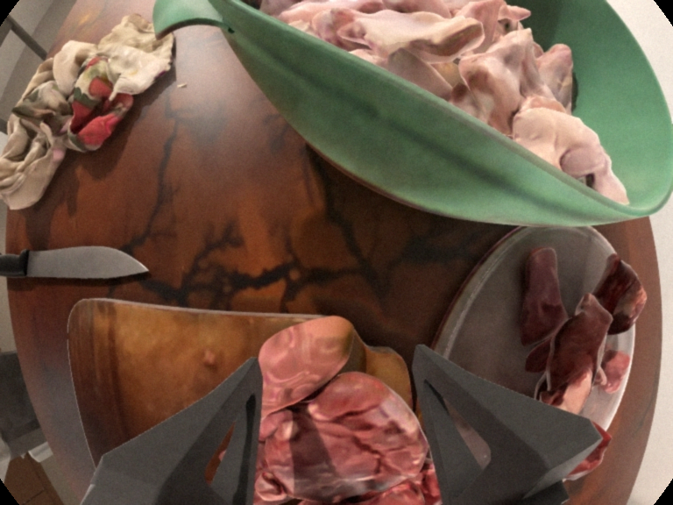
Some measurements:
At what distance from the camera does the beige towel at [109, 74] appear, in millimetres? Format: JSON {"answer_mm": 153}
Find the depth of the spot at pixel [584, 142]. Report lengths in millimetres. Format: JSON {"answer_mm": 81}
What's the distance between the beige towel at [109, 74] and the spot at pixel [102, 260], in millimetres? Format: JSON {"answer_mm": 166}
